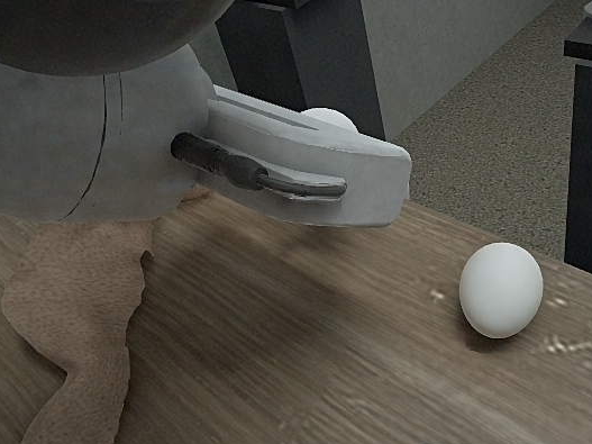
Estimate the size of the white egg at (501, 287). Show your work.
True size ≈ 5.1 cm
Edges: (501, 242), (501, 338)
Size in the image = 338 - 242 = 96 px
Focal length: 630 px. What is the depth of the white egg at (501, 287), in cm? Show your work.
Depth = focal length · true size / size in the image = 630 · 5.1 / 96 = 33.5 cm
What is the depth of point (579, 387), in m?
0.32
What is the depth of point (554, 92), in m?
2.03
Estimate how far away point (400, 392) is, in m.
0.33
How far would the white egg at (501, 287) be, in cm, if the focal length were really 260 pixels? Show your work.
Depth = focal length · true size / size in the image = 260 · 5.1 / 96 = 13.8 cm
